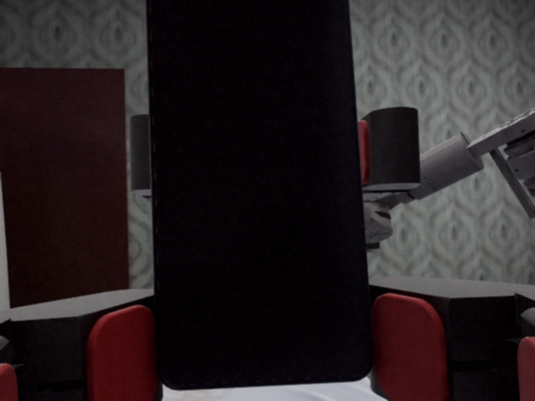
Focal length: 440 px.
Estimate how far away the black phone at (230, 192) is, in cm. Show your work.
Physical span ≈ 7.2 cm
Opposite edges: (151, 195), (362, 189)
Apparent span = sqrt((362 - 151)^2 + (195 - 189)^2) = 211 px
Depth = focal length * physical span / apparent span = 440 * 7.2 / 211 = 15.0 cm
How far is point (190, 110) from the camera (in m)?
0.153
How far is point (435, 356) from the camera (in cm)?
12.5
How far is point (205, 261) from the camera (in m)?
0.148
